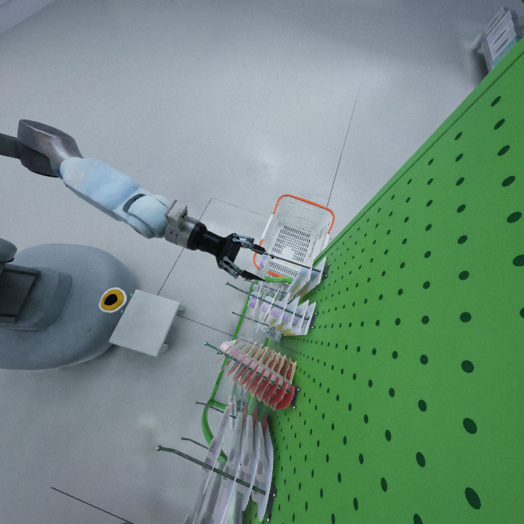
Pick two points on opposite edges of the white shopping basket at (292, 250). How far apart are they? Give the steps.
Actual size ≈ 34.9 cm
Edges: (268, 219), (328, 240)
Size in pixels = √((328 - 268)² + (240 - 219)²) = 64 px
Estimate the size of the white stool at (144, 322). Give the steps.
Actual size ≈ 23.0 cm
Edges: (123, 313), (168, 332)
Size in pixels = √((168 - 123)² + (332 - 313)²) = 49 px
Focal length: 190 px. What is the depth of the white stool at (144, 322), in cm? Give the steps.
Distance = focal length × actual size / size in pixels = 190 × 23.0 / 49 = 89.2 cm
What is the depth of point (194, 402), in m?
0.941
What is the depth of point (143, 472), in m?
0.841
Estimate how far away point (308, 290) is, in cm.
44.1
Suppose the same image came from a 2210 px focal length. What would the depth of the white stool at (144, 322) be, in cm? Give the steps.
Distance = focal length × actual size / size in pixels = 2210 × 23.0 / 49 = 1037.3 cm
